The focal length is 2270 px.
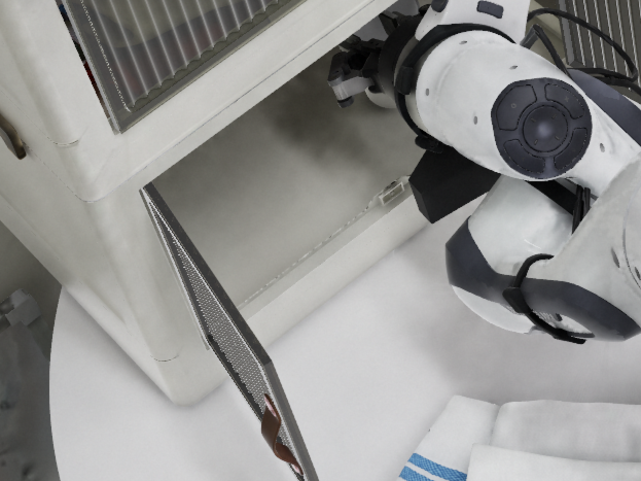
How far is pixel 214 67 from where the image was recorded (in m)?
1.580

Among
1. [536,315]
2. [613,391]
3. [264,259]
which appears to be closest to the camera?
[536,315]

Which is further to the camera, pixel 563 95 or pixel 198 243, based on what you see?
pixel 198 243

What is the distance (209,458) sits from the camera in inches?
69.36

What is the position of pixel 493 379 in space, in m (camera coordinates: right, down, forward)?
(0.133, 0.107, 1.753)

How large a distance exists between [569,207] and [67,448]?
46.8cm

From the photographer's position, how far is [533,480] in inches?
63.99

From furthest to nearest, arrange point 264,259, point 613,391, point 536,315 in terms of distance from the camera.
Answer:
point 264,259
point 613,391
point 536,315

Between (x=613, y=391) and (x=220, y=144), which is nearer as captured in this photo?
(x=613, y=391)

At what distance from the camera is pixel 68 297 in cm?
188.3

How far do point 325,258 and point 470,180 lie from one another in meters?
0.148

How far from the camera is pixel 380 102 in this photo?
6.299 ft

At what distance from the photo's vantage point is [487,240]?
1.599 meters

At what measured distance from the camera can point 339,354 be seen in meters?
1.795

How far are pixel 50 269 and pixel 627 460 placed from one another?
1.736 feet

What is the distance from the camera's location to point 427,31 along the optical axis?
164.6cm

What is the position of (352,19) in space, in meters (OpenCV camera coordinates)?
(0.023, -0.160, 1.643)

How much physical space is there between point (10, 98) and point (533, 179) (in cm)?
36.3

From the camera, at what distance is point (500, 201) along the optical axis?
1.608 meters

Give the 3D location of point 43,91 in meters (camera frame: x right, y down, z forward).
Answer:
(-0.181, -0.098, 1.491)

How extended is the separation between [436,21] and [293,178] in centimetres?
29.9

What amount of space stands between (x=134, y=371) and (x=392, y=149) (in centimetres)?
28.6

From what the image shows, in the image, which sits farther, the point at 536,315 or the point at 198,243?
the point at 198,243
